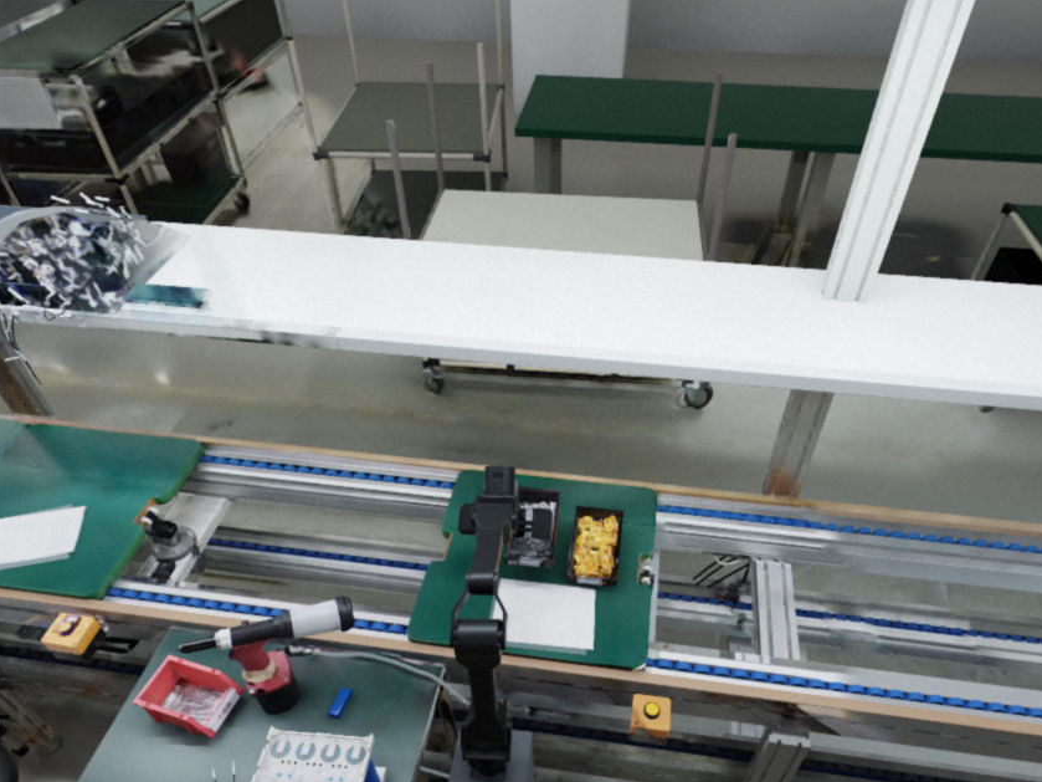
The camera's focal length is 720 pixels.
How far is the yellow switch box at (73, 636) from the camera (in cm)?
142.6
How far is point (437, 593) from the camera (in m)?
1.547
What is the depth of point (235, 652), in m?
1.267
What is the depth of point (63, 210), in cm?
138.6
